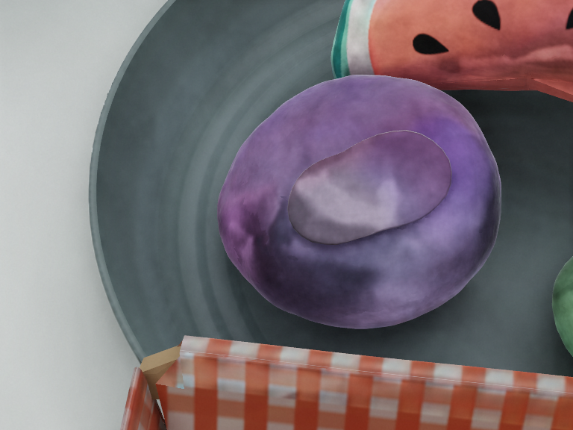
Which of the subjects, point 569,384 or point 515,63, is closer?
point 569,384

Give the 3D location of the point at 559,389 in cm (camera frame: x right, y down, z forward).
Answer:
(5.6, 3.6, 28.0)

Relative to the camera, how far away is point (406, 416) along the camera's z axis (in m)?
0.289

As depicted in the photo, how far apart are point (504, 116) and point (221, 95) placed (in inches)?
3.67

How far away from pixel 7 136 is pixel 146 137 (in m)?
0.056

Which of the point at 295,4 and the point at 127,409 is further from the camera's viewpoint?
the point at 295,4

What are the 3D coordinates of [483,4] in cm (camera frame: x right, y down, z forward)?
(5.7, -6.1, 39.6)

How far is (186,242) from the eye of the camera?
0.419 metres

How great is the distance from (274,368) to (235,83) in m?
0.187

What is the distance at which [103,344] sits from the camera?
0.407 m

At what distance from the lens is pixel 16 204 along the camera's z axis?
0.438 m

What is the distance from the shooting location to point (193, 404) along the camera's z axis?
11.63 inches

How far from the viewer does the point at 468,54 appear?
0.400 m

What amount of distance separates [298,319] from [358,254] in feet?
0.185

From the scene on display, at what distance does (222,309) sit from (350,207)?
67 millimetres

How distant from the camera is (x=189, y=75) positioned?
17.59 inches

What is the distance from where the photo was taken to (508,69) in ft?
1.314

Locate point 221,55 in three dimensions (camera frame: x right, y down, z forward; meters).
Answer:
(-0.021, -0.053, 0.456)

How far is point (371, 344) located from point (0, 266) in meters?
0.118

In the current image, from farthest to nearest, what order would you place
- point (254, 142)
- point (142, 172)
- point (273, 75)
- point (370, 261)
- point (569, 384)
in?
point (273, 75)
point (142, 172)
point (254, 142)
point (370, 261)
point (569, 384)

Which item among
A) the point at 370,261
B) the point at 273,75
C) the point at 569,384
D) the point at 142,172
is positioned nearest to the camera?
the point at 569,384

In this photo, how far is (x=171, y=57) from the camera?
44.0cm
